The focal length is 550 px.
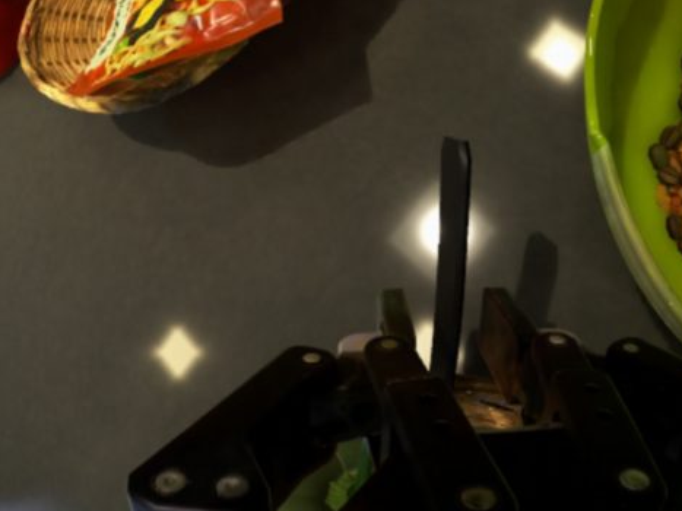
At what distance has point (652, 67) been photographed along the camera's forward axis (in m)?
0.19

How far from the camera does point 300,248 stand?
0.27 metres

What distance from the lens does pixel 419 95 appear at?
0.833 feet

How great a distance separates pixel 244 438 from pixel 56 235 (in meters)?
0.31

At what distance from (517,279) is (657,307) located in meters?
0.10

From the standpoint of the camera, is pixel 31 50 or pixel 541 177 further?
pixel 31 50

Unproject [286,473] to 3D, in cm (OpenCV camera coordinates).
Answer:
(-1.2, 4.8, 11.3)

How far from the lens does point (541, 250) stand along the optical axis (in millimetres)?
226

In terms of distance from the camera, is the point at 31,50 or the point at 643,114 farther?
the point at 31,50

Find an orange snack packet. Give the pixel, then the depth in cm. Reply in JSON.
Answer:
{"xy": [140, 31], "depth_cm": 21.2}

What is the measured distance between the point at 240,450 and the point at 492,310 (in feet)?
0.31

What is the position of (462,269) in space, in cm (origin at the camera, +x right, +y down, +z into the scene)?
(3.3, 0.4, 14.4)

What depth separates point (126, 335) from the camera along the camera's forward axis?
30.8 centimetres

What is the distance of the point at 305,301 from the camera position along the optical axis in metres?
0.27

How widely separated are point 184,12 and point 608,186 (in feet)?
0.58

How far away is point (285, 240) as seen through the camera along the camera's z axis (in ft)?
0.90

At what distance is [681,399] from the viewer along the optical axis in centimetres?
10.2

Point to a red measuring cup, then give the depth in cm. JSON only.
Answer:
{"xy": [5, 34], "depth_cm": 36.2}

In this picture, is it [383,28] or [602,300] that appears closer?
[602,300]
